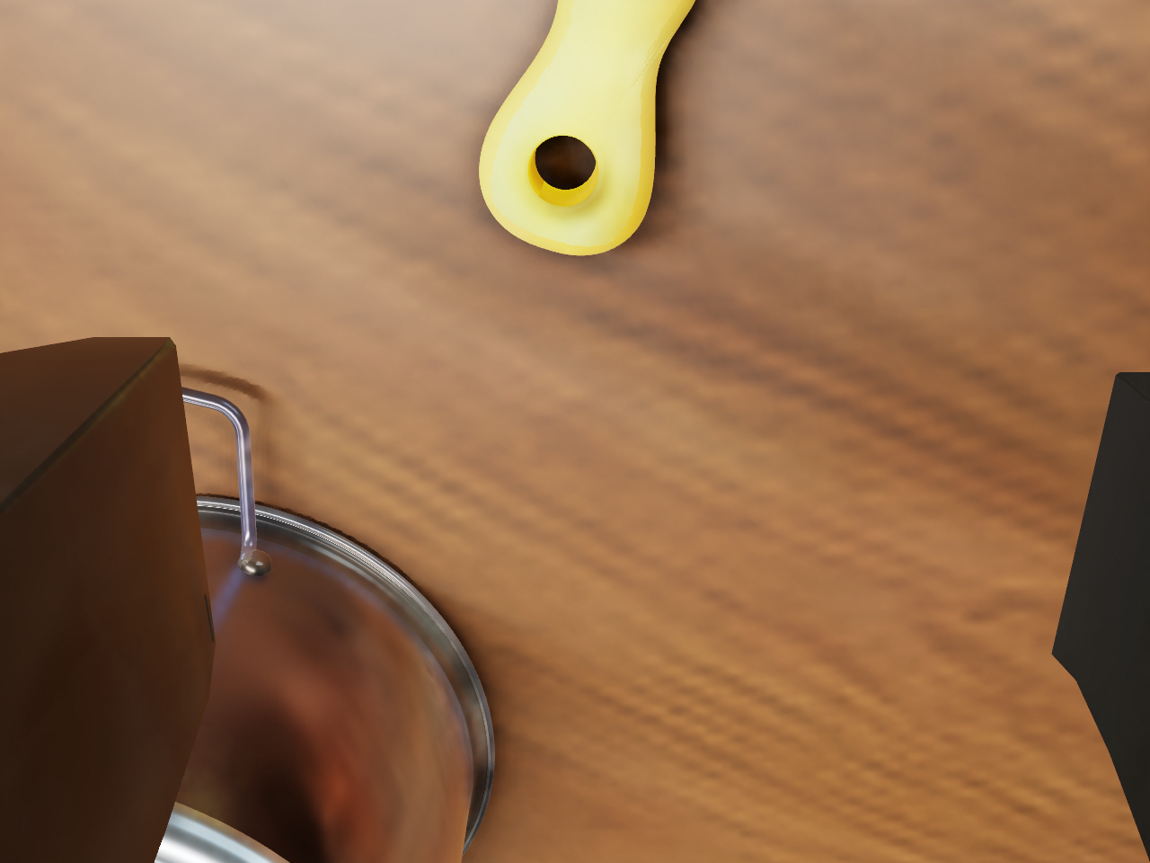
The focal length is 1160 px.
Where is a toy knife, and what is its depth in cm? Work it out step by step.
Location: (620, 57)
Edges: (505, 99), (654, 132)
Apparent size = sqrt((654 - 505)^2 + (132 - 99)^2) = 153 px
Actual size ≈ 1.9 cm
Depth = focal length * actual size / apparent size = 1160 * 1.9 / 153 = 14.4 cm
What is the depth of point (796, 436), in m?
0.178
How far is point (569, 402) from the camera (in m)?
0.177
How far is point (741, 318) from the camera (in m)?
0.171
